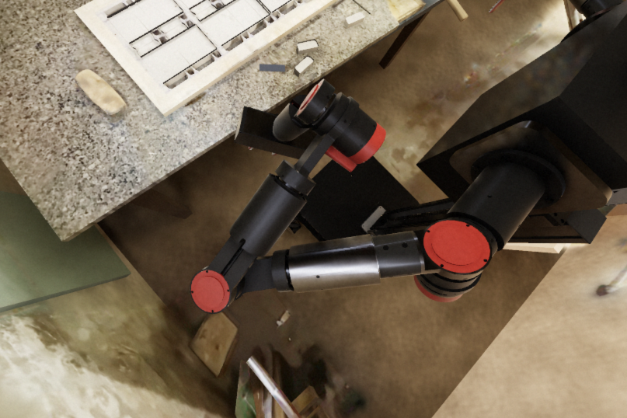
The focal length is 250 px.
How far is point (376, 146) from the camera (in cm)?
29.1
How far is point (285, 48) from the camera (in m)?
0.811
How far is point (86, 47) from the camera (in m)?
0.730
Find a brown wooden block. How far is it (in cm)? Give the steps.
Location: (214, 343)
Edge pixels: (197, 331), (230, 346)
Span in the image = √((230 - 197)² + (346 - 331)²) = 36 px
Actual span ≈ 20.1 cm
Distance = focal length × actual span / span in the image = 250 × 20.1 / 36 = 139.6 cm
